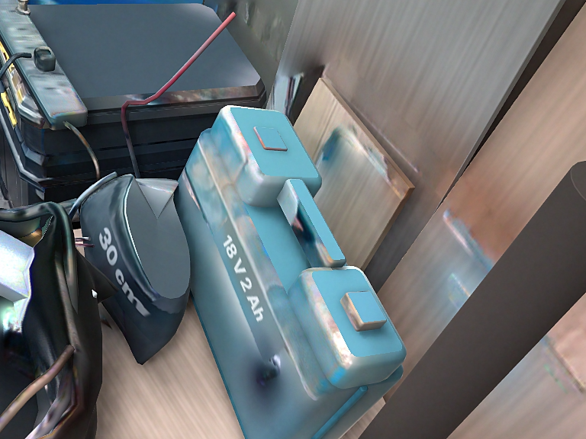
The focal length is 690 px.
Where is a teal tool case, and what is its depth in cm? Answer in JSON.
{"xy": [300, 343], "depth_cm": 81.3}
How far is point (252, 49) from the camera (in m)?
1.51
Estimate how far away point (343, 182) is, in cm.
110.7
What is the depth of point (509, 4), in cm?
82.9
